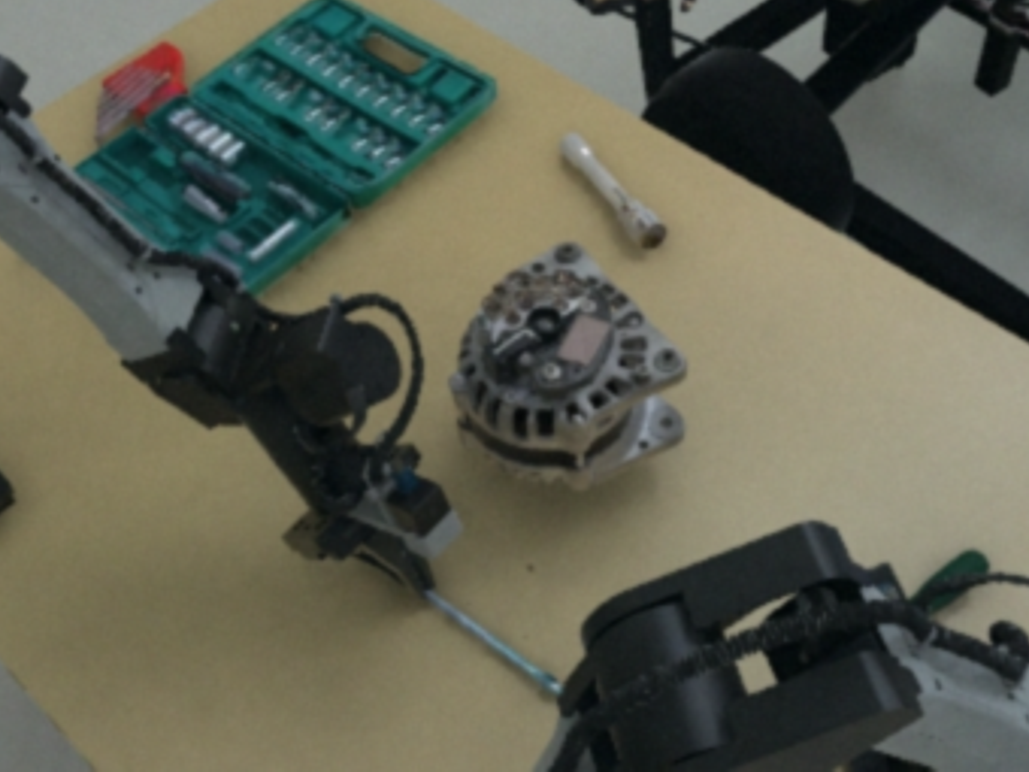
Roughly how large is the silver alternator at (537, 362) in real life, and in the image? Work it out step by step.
True size ~ 16.9 cm
Edge pixels: (481, 303), (635, 464)
Size in the image = sqrt((635 - 481)**2 + (464 - 303)**2) = 223 px
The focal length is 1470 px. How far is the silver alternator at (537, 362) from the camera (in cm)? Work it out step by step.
Depth = focal length * true size / size in the image = 1470 * 16.9 / 223 = 111.4 cm
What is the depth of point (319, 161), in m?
1.383
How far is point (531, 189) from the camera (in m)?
1.372
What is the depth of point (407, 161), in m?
1.374
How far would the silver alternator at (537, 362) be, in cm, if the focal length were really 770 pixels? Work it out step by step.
Depth = focal length * true size / size in the image = 770 * 16.9 / 223 = 58.4 cm
